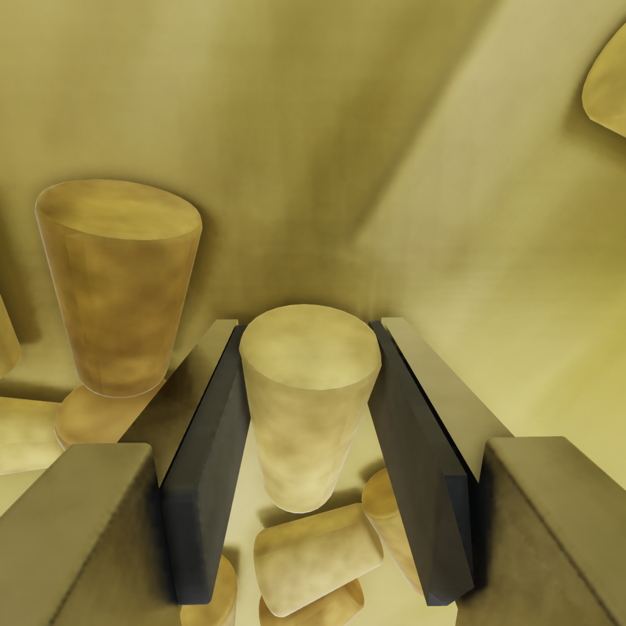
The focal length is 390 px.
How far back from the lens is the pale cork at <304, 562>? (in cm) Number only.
9.7
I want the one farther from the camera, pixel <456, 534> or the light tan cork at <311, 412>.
light tan cork at <311, 412>
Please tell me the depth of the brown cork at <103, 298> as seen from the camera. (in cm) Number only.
5.7
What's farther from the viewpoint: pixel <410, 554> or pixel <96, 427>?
pixel <410, 554>
